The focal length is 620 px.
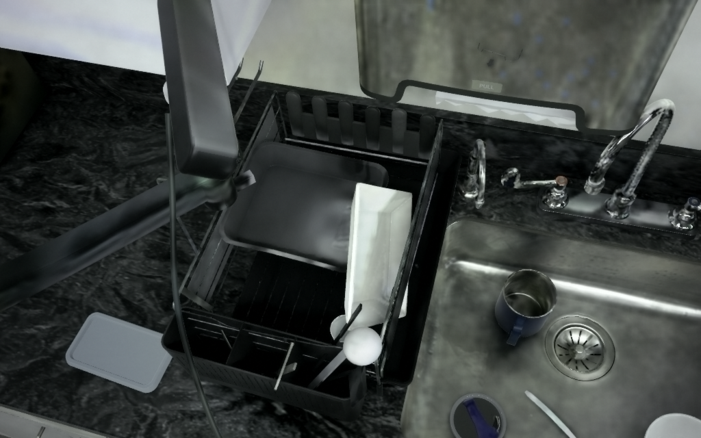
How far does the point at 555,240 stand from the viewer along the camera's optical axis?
104.3cm

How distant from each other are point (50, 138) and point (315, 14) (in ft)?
2.012

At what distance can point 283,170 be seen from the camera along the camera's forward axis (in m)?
0.980

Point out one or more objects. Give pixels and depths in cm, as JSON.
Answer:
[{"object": "faucet spout", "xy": [604, 161], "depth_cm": 77.6}, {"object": "light grey lid", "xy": [96, 350], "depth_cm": 95.7}, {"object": "blue cup", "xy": [524, 317], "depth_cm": 100.5}]

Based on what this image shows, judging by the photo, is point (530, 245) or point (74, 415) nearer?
point (74, 415)

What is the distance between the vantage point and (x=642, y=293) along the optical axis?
1092 millimetres

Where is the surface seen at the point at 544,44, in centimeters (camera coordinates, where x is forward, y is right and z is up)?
(62.5, 19.6, 17.6)

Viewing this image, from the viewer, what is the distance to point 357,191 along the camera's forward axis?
773mm

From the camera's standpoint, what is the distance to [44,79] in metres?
1.256

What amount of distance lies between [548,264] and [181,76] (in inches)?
34.14

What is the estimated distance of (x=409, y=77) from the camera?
2.352 feet

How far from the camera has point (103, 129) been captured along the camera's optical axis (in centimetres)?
120.7

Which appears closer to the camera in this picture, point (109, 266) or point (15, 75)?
point (109, 266)

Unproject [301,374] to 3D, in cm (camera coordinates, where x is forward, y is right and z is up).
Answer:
(85.1, -6.7, -21.4)

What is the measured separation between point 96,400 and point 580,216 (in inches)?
31.93

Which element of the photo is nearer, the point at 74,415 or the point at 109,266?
the point at 74,415

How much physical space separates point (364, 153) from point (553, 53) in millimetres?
466

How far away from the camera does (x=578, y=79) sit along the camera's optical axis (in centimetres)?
65.3
